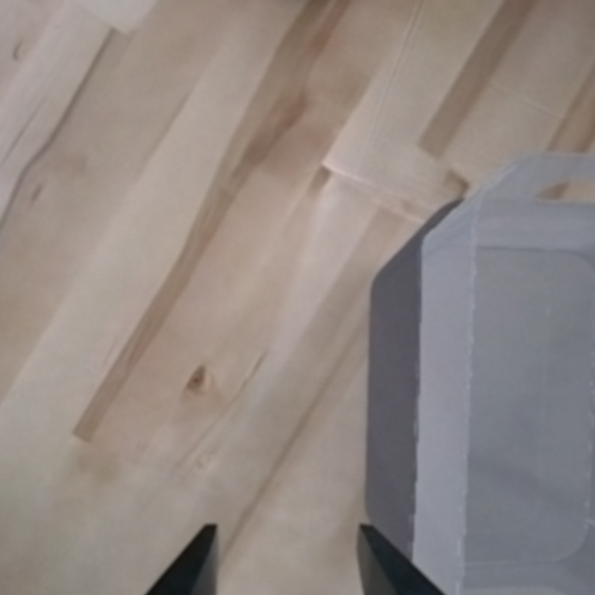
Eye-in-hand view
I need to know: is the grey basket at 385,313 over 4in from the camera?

Yes

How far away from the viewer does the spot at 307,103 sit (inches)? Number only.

10.5

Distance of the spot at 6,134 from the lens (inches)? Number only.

9.2

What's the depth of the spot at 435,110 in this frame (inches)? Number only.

11.0

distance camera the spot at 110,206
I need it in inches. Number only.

9.4

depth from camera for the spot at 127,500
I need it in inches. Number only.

8.4

